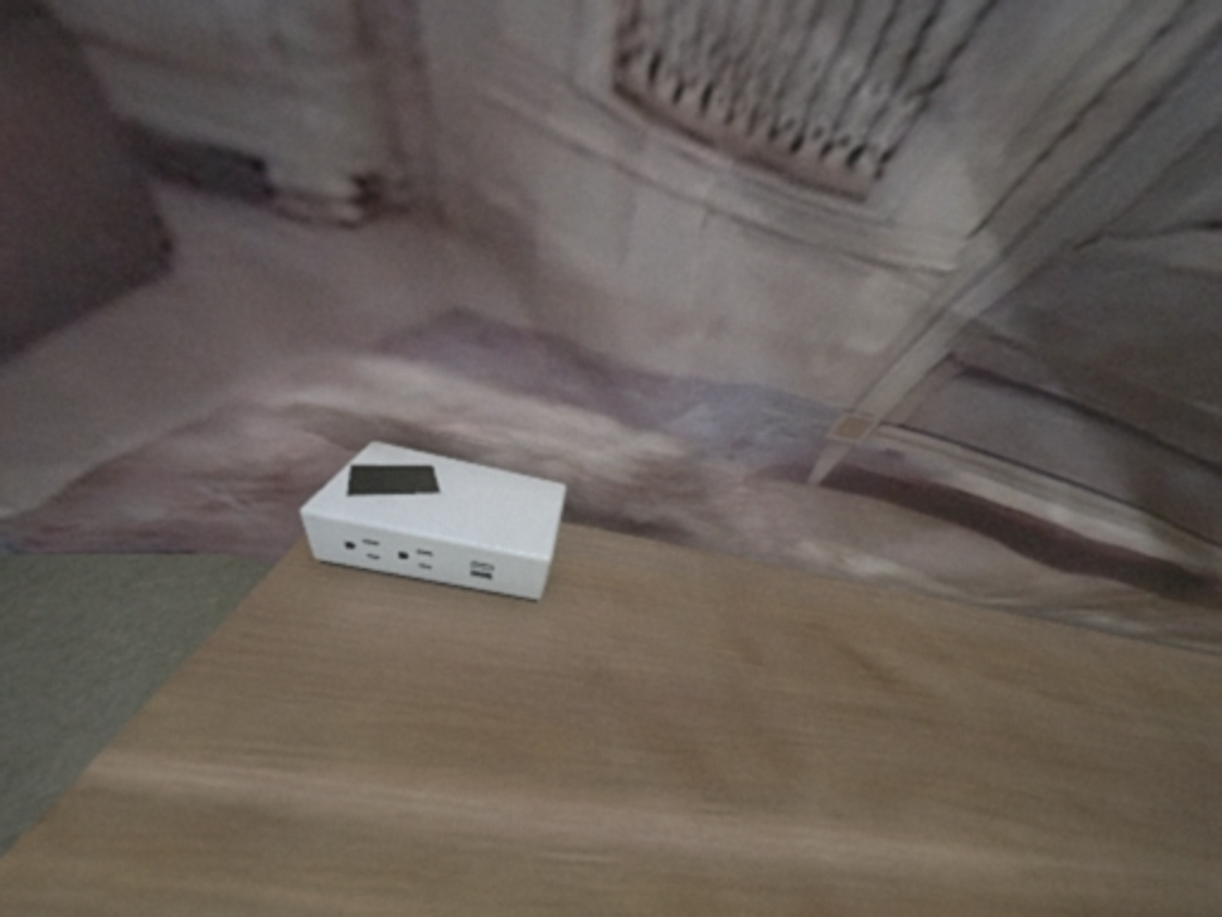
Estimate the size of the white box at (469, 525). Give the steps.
Real size ≈ 13.8 cm
Endpoints: (315, 495), (555, 543)
Apparent size = √((555 − 315)² + (543 − 495)²) = 245 px
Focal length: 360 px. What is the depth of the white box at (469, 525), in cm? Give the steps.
Distance from the camera = focal length × real size / apparent size = 360 × 13.8 / 245 = 20.3 cm
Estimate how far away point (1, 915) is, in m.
0.114
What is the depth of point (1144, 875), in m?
0.209
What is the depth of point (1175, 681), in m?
0.346
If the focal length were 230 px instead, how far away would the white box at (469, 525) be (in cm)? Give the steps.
Distance from the camera = focal length × real size / apparent size = 230 × 13.8 / 245 = 13.0 cm
